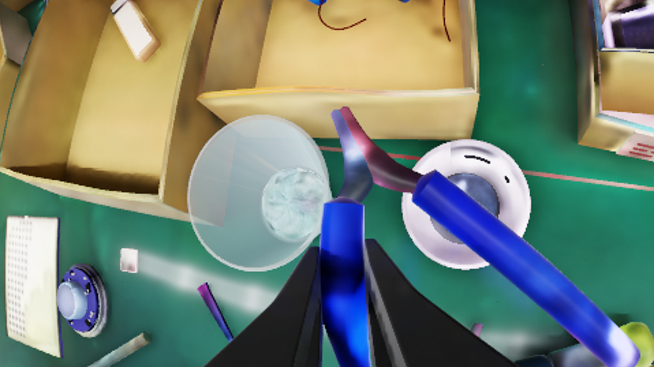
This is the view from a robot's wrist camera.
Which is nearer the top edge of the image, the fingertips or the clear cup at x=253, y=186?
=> the clear cup at x=253, y=186
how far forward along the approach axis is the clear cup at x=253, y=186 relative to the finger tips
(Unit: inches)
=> 4.4 inches
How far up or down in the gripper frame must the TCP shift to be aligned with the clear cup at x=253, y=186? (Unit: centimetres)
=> down: 4.8 centimetres
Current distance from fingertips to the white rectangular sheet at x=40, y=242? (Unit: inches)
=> 13.3 inches
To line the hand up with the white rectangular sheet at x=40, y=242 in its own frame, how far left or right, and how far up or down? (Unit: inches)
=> left: 11.1 inches, then down: 5.0 inches
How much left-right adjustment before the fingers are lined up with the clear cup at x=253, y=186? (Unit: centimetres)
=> left: 5.1 centimetres
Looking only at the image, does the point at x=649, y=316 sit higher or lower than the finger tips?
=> lower
